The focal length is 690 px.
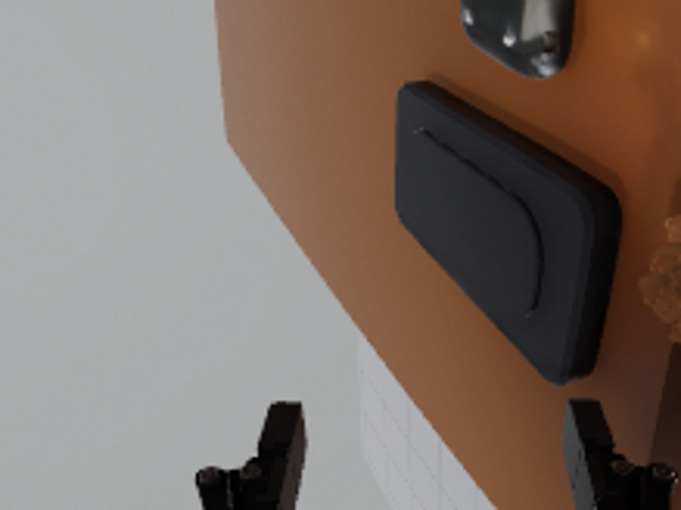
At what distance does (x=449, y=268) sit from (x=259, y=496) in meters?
0.195

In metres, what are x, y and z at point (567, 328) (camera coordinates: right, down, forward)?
(0.080, 0.026, 0.235)

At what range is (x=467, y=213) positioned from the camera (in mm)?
287

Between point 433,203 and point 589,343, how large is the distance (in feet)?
0.360

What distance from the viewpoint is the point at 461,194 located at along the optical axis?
0.290m

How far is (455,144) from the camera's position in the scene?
0.959ft

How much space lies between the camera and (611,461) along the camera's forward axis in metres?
0.146

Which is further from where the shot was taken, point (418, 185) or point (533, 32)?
point (418, 185)

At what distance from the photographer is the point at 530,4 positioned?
21.2 cm

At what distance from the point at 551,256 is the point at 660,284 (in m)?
0.074

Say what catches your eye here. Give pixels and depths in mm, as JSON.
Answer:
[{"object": "black smartphone", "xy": [474, 188], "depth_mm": 277}, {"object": "black earbud case", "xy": [502, 10], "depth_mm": 226}]

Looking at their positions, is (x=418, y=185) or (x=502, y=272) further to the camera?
(x=418, y=185)

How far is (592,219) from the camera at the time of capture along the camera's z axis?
0.697 ft

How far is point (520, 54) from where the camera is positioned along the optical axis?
0.223 meters

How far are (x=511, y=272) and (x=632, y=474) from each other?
12.7 cm

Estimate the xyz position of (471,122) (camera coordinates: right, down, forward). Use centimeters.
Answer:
(5.4, -5.5, 27.9)

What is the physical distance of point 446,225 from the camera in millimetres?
311
